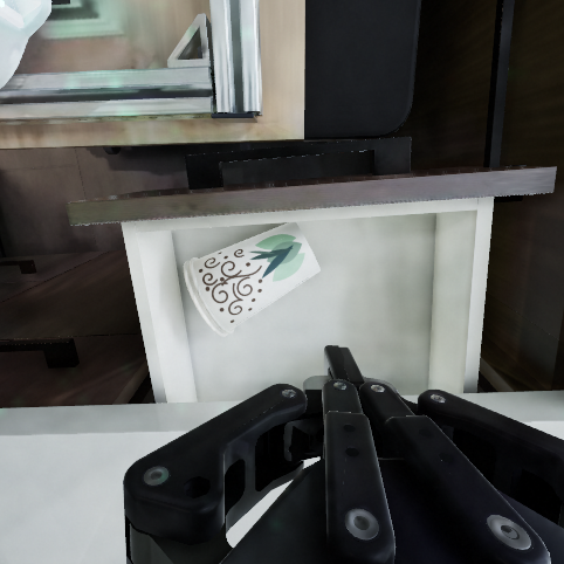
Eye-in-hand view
TCP lateral offset to the white patterned paper cup at <253, 280> - 2 in to the left.
left/right shift for point <492, 38> - 8 in to the right.
gripper-frame vertical shift to point <210, 263> - 1 in up.
lateral move to align with point <210, 263> - 4 in to the left.
